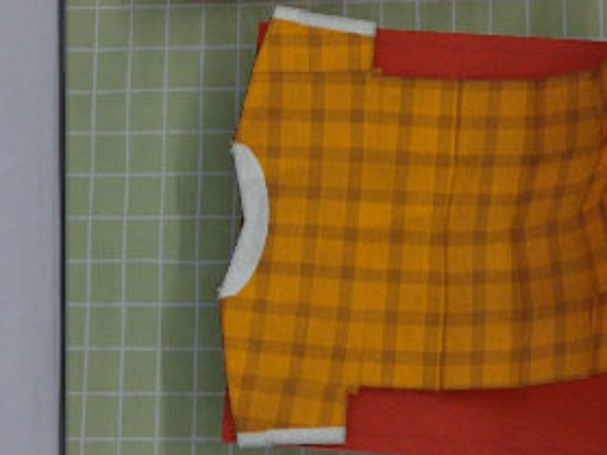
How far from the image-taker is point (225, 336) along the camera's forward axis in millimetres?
2272

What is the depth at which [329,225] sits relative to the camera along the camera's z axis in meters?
2.293

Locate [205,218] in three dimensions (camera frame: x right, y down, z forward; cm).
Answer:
(-10.2, -0.9, 238.7)

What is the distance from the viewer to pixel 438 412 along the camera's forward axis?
88.41 inches

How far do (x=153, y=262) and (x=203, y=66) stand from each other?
0.711 ft

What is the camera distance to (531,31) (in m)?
2.413

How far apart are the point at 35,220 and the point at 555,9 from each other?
1.935 feet

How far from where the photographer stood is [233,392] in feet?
7.409

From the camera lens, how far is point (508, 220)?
7.407 feet

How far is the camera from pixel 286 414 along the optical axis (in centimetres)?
225.0

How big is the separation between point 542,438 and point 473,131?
31.4 centimetres

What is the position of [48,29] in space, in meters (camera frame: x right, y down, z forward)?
(-0.266, -0.207, 2.406)

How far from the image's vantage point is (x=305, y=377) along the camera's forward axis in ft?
7.406

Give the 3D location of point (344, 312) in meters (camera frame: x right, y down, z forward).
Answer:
(0.041, 0.084, 2.271)

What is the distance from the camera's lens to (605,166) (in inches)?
85.47
